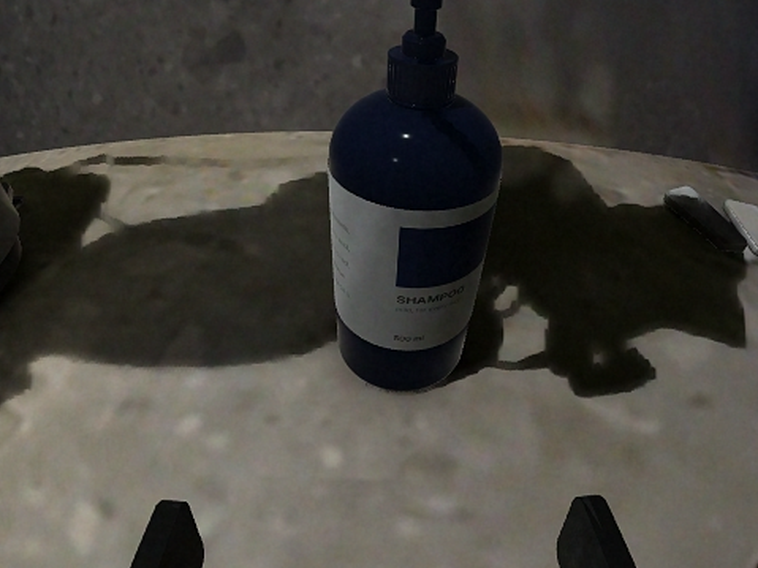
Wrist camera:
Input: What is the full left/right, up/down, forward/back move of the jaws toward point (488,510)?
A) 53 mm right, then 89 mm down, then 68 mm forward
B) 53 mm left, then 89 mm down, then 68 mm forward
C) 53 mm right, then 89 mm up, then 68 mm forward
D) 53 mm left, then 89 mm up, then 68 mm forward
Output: A
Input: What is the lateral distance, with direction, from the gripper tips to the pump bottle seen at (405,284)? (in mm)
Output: 12 mm right.
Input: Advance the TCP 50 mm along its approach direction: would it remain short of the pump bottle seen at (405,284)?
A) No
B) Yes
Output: B
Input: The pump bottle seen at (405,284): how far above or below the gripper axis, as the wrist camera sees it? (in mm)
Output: 12 mm up.
